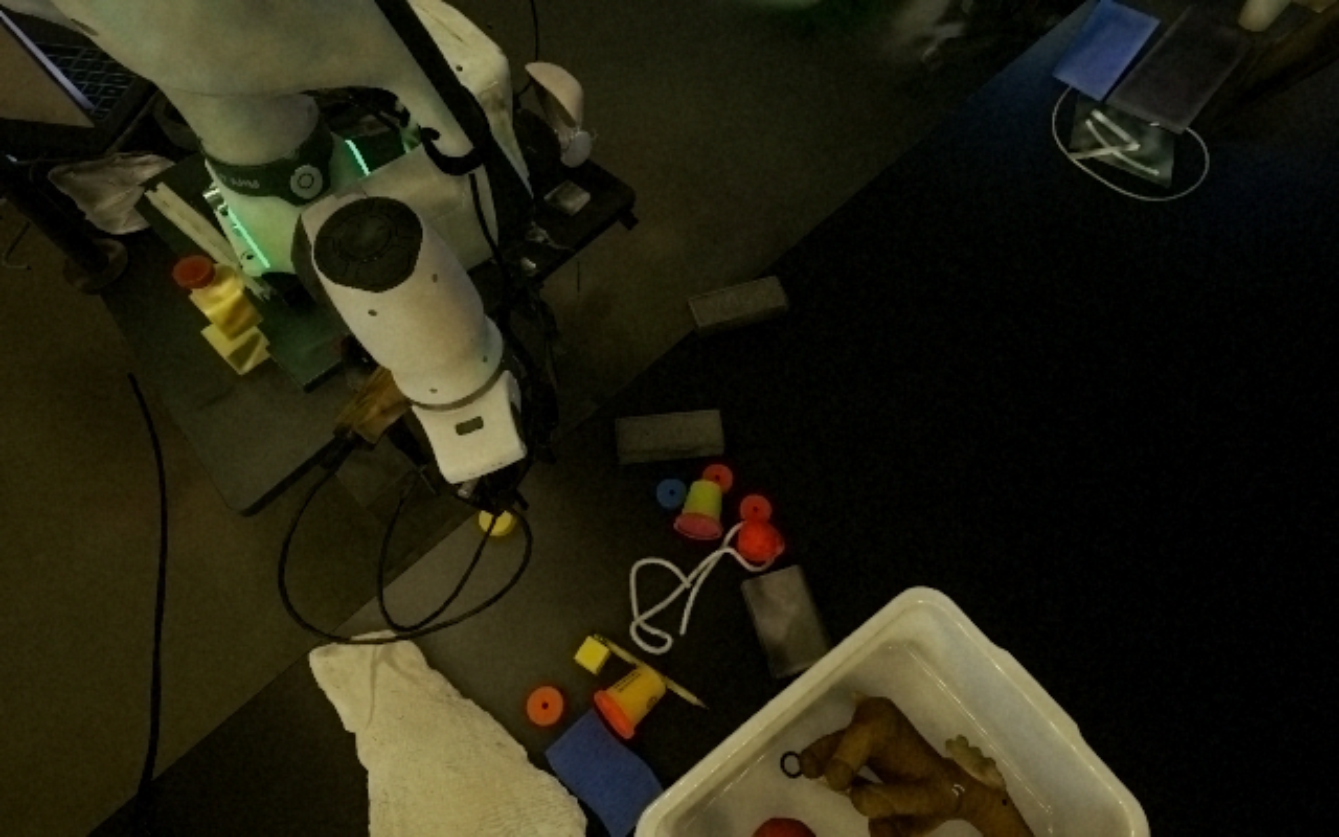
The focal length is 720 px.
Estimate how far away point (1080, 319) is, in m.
0.956
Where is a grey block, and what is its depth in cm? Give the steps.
Position in the image: (655, 434)
Opposite edges: (617, 441), (723, 431)
Size in pixels = √((723 − 617)² + (441 − 431)²) = 106 px
Actual size ≈ 12.5 cm
Depth = focal length × actual size ÷ size in pixels = 720 × 12.5 ÷ 106 = 84.9 cm
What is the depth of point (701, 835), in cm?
66.4
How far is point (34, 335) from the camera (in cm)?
178.4
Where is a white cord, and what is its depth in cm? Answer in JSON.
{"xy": [632, 584], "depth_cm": 77.2}
